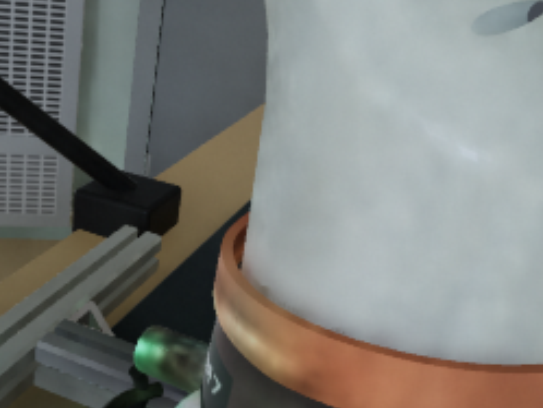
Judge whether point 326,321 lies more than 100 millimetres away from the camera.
Yes.
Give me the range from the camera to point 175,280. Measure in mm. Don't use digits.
Six hundred twenty-six millimetres.
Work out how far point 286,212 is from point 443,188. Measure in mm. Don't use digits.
Forty-four millimetres.
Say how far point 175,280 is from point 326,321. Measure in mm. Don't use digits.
Four hundred thirty-nine millimetres.
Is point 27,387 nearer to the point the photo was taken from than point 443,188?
No.
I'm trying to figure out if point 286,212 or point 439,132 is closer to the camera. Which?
Point 439,132.
